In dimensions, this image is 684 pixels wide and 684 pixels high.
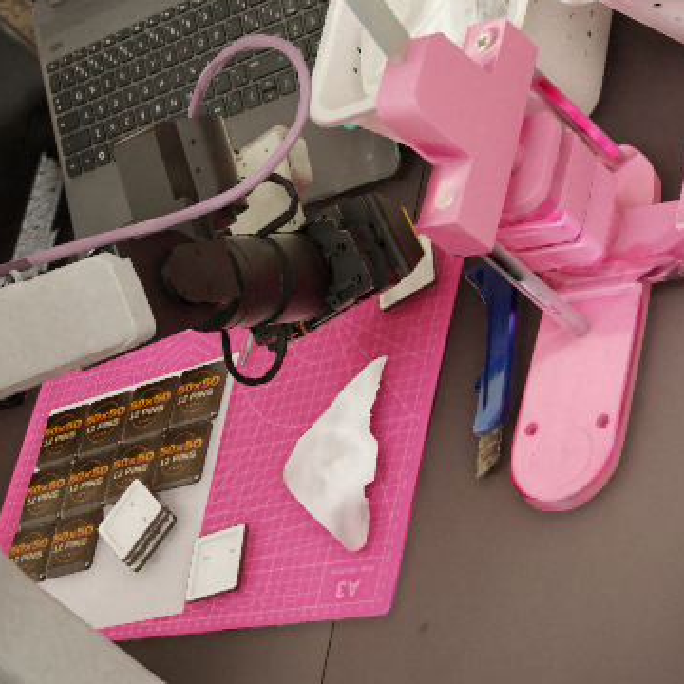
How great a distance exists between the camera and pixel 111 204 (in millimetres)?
1567

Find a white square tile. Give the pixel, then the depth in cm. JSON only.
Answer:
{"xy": [211, 582], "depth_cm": 129.0}

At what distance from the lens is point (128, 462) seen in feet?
4.650

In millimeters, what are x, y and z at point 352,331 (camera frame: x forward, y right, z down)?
(1326, 7, -7)

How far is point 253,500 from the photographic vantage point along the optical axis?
1308 millimetres

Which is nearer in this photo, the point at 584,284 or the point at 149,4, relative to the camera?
the point at 584,284

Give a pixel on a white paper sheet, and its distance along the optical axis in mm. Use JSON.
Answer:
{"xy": [160, 591], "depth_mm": 1327}

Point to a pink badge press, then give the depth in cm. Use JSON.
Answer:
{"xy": [527, 194], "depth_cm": 109.5}

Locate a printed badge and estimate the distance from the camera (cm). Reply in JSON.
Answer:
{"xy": [190, 441], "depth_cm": 137.7}

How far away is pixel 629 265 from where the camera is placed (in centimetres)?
114.5

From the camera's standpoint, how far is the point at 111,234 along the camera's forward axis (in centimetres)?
102.5

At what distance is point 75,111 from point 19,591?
29.66 inches

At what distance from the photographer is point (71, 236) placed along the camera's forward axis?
1656mm

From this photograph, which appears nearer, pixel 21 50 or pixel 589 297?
pixel 589 297

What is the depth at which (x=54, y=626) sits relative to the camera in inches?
36.13

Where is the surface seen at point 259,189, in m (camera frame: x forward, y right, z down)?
(1.200, -0.053, -0.099)

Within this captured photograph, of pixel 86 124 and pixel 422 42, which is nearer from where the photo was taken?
pixel 422 42

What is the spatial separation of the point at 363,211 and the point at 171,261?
19.6cm

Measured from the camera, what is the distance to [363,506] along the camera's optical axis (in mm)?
1215

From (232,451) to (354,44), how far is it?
12.03 inches

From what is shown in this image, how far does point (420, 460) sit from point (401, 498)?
0.092 ft
